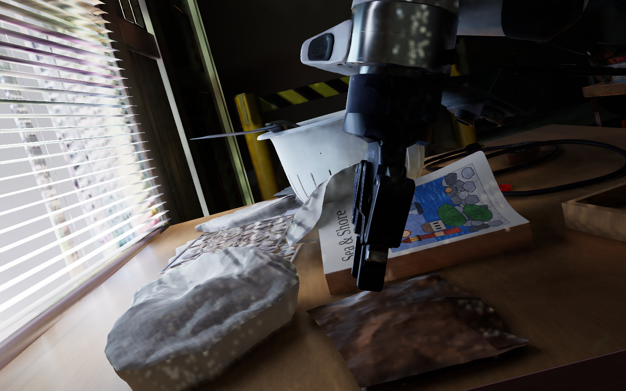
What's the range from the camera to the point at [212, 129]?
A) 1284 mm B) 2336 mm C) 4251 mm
B
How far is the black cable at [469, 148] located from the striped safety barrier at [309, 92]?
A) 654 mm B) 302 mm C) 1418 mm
A
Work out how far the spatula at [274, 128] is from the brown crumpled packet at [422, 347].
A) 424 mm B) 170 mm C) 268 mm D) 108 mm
A
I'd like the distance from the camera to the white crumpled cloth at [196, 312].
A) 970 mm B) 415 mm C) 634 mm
B
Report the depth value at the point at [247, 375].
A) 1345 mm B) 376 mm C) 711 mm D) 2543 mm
B
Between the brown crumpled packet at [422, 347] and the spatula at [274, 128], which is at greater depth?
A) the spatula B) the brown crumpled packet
A
